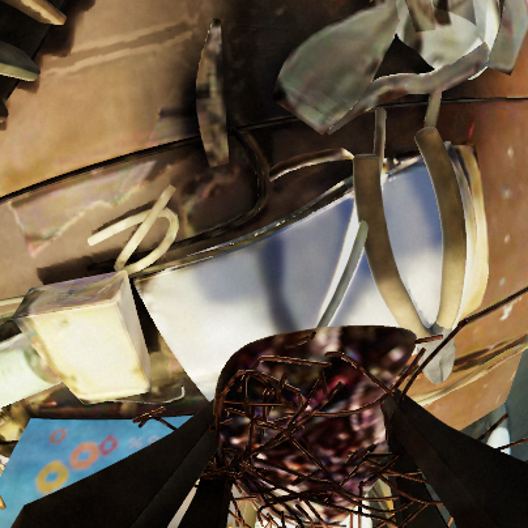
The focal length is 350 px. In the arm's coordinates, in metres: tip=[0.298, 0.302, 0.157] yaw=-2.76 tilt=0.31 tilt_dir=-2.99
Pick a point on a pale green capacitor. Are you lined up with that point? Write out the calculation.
Pale green capacitor: pixel (0, 377)
Going straight down, the gripper lands at: (265, 303)
Gap right in the image ≈ -0.139 m
Gap up in the image ≈ -0.012 m
Image right, in the arm's axes = (cos(yaw), sin(yaw)) = (cos(-2.76), sin(-2.76)) = (-0.928, -0.372)
Image up, in the arm's axes = (-sin(yaw), cos(yaw)) = (0.372, -0.928)
Move = gap right · image right + gap up · image up = -0.139 · (-0.928, -0.372) + (-0.012) · (0.372, -0.928) = (0.125, 0.063) m
Goal = tip + move = (0.298, 0.302) + (0.125, 0.063) = (0.423, 0.365) m
Distance to move = √(0.125² + 0.063²) = 0.140 m
Lined up (within 0.02 m)? 0.140 ≥ 0.02, so no
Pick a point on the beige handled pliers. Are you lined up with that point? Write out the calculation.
Beige handled pliers: pixel (456, 237)
Going straight down, the gripper lands at: (265, 303)
Gap right in the image ≈ 0.101 m
Gap up in the image ≈ 0.023 m
Image right, in the arm's axes = (cos(yaw), sin(yaw)) = (cos(-2.76), sin(-2.76)) = (-0.928, -0.372)
Image up, in the arm's axes = (-sin(yaw), cos(yaw)) = (0.372, -0.928)
Move = gap right · image right + gap up · image up = 0.101 · (-0.928, -0.372) + 0.023 · (0.372, -0.928) = (-0.085, -0.059) m
Goal = tip + move = (0.298, 0.302) + (-0.085, -0.059) = (0.213, 0.243) m
Distance to move = √((-0.085)² + (-0.059)²) = 0.103 m
Lined up (within 0.02 m)? 0.103 ≥ 0.02, so no
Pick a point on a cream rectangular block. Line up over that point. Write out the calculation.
Cream rectangular block: pixel (80, 349)
Going straight down, the gripper lands at: (265, 303)
Gap right in the image ≈ -0.087 m
Gap up in the image ≈ 0.000 m
Image right, in the arm's axes = (cos(yaw), sin(yaw)) = (cos(-2.76), sin(-2.76)) = (-0.928, -0.372)
Image up, in the arm's axes = (-sin(yaw), cos(yaw)) = (0.372, -0.928)
Move = gap right · image right + gap up · image up = -0.087 · (-0.928, -0.372) + 0.000 · (0.372, -0.928) = (0.081, 0.032) m
Goal = tip + move = (0.298, 0.302) + (0.081, 0.032) = (0.379, 0.334) m
Distance to move = √(0.081² + 0.032²) = 0.087 m
Lined up before moving (within 0.02 m)? 0.087 ≥ 0.02, so no
